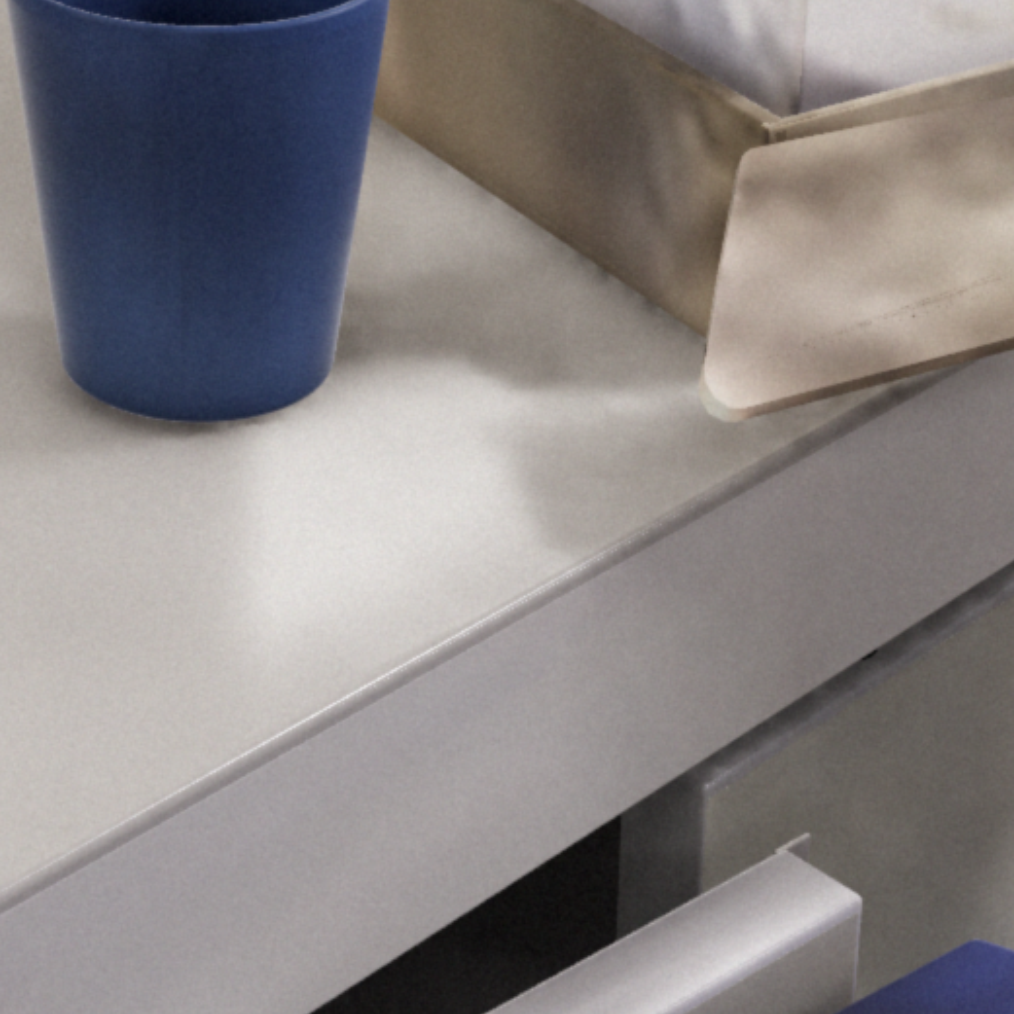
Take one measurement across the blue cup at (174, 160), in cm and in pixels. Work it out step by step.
True size ≈ 6.1 cm
Endpoints: (29, 160), (365, 160)
Size in the image = 365 - 29 = 336 px
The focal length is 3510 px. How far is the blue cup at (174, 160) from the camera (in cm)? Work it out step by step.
Distance = focal length × true size / size in the image = 3510 × 6.1 / 336 = 63.7 cm
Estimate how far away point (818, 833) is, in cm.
69.0
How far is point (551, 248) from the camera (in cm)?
71.5
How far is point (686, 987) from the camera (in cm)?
59.9
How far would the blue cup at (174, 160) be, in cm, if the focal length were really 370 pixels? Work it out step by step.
Distance = focal length × true size / size in the image = 370 × 6.1 / 336 = 6.7 cm
